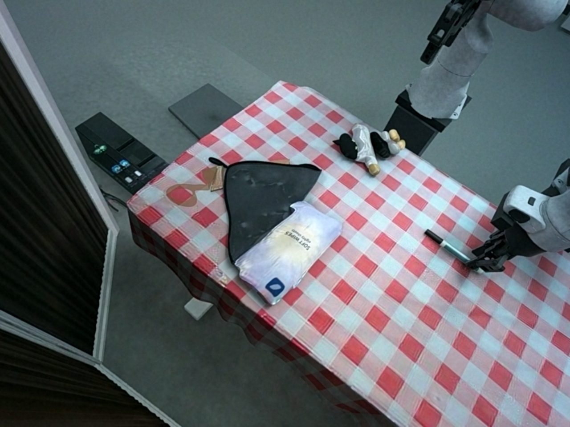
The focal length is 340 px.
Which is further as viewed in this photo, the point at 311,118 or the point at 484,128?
the point at 484,128

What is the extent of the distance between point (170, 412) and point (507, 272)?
1067mm

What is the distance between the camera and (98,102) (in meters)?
1.74

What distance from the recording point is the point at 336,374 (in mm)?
608

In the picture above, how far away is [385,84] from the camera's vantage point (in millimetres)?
2234

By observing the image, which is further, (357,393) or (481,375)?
(481,375)

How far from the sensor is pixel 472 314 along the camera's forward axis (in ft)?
2.35

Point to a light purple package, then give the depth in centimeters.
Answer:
(283,248), 65.1 centimeters

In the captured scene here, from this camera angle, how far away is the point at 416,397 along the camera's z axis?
0.61 meters

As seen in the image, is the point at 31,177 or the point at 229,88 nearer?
the point at 31,177

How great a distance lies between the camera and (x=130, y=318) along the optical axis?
122.4cm

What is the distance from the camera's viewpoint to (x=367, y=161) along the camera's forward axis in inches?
34.27

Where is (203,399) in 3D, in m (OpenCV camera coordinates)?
(-0.271, 0.622, 1.130)

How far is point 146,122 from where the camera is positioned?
1.72 m

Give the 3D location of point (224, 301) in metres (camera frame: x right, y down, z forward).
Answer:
(-0.127, 0.185, 0.707)

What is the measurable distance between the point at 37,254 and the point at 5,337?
260 millimetres

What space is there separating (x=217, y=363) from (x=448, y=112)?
3.653ft

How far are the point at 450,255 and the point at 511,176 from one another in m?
1.53

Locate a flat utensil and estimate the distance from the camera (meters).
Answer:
[219,175], 0.786 meters
